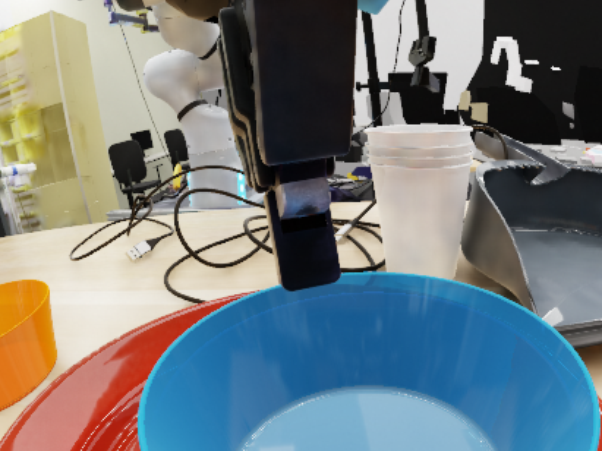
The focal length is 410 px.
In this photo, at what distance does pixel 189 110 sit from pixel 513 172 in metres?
0.696

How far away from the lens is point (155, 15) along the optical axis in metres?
0.689

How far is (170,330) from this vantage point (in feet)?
0.725

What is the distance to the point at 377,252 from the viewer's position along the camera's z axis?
0.364 metres

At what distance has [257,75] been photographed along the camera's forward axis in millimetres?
108

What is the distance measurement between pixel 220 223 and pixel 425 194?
310mm

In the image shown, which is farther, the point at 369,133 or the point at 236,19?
the point at 369,133

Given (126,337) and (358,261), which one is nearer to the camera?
(126,337)

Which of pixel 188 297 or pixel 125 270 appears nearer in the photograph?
pixel 188 297

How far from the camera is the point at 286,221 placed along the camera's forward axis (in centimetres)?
15.3

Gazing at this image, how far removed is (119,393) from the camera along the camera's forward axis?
177 mm

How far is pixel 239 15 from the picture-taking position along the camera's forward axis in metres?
0.133

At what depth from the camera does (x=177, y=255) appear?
1.358 ft

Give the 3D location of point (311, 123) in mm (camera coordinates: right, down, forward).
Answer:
(3, -30, 117)

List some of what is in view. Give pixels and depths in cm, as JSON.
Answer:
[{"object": "orange bowl", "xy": [12, 317], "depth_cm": 26.0}]

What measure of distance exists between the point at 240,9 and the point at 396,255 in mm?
210

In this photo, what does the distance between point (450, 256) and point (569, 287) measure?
0.091m

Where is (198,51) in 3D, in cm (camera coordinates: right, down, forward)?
(-19.9, -35.7, 77.1)
